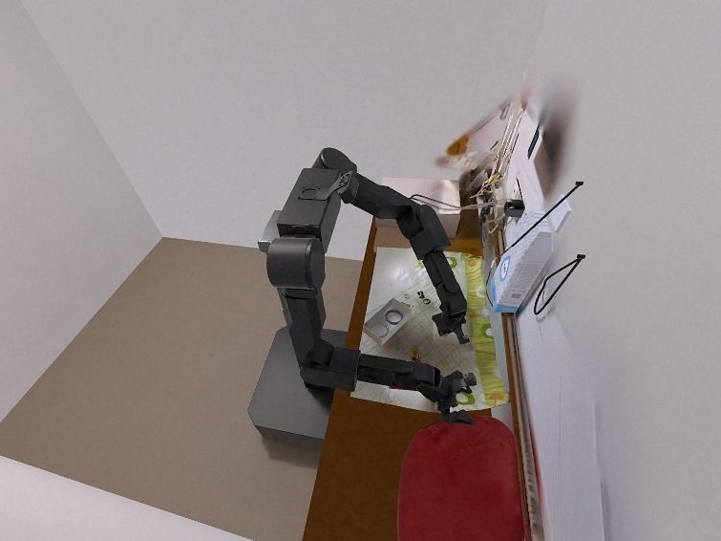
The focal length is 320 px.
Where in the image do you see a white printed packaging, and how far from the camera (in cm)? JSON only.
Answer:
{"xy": [504, 296], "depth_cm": 115.7}

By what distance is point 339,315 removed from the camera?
2.243 metres

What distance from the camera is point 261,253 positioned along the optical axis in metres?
2.688

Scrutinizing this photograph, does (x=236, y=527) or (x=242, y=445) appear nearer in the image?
(x=236, y=527)

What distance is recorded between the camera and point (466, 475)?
2.831 feet

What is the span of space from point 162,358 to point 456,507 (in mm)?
1954

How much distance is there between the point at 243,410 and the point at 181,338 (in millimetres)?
735

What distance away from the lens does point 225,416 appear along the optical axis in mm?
1751

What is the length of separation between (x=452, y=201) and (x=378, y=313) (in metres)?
0.726

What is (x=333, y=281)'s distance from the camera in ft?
8.095

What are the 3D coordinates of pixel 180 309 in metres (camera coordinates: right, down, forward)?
(-1.349, 0.290, 2.278)

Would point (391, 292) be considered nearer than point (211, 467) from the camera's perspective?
Yes

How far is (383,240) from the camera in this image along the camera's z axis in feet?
5.313

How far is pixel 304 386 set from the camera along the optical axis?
163.5 cm

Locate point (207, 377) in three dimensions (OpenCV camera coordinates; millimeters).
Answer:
(-964, 672, 1912)

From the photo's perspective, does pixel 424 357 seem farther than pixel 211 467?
No

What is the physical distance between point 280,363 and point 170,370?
2.698 feet

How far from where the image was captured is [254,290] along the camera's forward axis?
7.898 ft
